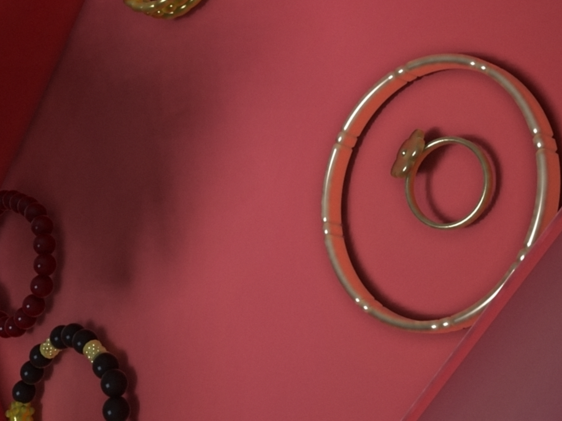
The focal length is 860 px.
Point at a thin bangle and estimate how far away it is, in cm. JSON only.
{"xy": [466, 319], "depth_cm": 16.4}
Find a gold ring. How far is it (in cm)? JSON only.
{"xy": [415, 151], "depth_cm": 17.7}
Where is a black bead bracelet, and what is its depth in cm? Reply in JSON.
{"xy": [63, 338], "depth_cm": 27.6}
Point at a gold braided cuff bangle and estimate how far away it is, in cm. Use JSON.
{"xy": [162, 7], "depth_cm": 25.9}
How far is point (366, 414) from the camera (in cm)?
18.8
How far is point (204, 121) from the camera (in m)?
0.252
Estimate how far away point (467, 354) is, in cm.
11.6
